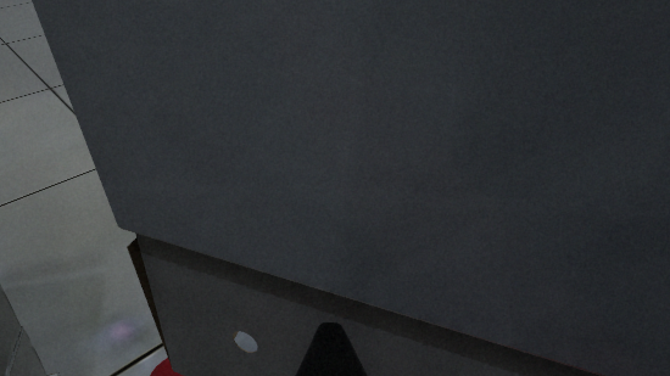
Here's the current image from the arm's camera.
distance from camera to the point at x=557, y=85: 7 cm
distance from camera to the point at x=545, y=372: 11 cm
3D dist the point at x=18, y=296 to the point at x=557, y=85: 68 cm
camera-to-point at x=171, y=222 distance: 12 cm
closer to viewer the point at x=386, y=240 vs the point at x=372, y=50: the point at x=372, y=50
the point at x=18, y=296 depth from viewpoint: 59 cm
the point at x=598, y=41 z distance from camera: 6 cm
